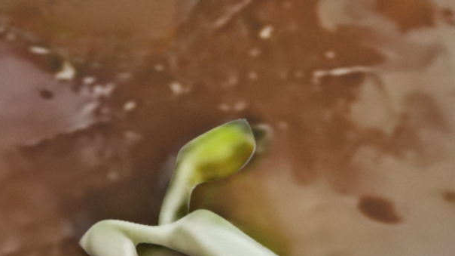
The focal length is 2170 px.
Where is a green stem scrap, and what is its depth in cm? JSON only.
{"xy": [239, 143], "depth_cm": 53.5}
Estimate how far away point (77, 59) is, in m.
0.558
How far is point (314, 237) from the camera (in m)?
0.519
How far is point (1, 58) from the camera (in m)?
0.559
